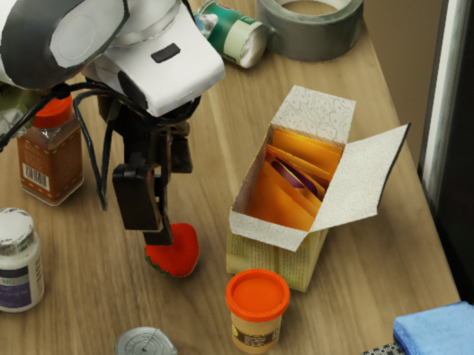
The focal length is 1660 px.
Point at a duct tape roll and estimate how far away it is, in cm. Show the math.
Location: (303, 44)
Edges: (255, 6), (363, 10)
Apparent size = sqrt((363 - 255)**2 + (10 - 6)**2) = 108 px
Physical size ~ 10.3 cm
Distance from the camera = focal length * physical size / apparent size = 1660 * 10.3 / 108 = 158.3 cm
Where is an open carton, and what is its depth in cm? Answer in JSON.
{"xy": [303, 111], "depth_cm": 140.7}
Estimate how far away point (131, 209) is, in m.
1.251
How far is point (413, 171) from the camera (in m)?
1.493
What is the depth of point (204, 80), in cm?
116.9
